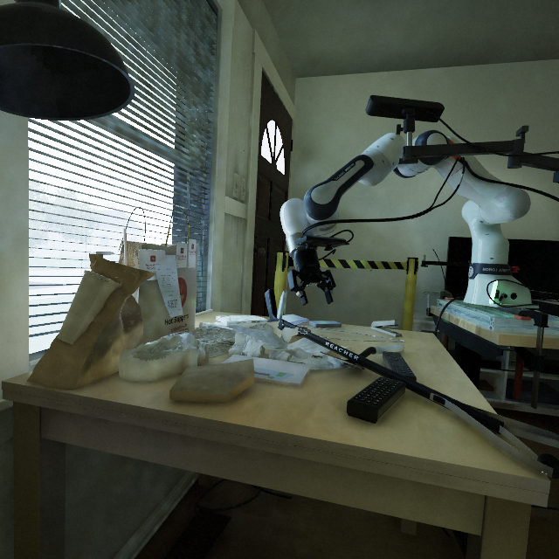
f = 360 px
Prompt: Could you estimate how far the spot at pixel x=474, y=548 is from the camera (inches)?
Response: ~20.4 inches

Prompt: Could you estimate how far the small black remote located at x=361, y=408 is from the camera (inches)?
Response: ~23.1 inches

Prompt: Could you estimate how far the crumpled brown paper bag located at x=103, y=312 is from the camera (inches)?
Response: ~27.9 inches

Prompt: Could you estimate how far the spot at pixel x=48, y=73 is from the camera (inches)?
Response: ~22.9 inches

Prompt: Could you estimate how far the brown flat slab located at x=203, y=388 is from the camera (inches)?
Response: ~24.9 inches

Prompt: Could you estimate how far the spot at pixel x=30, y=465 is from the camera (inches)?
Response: ~27.2 inches

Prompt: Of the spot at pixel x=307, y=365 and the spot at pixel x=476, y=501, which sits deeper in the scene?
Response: The spot at pixel x=307, y=365

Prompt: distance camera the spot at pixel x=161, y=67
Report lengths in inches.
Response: ~46.5 inches

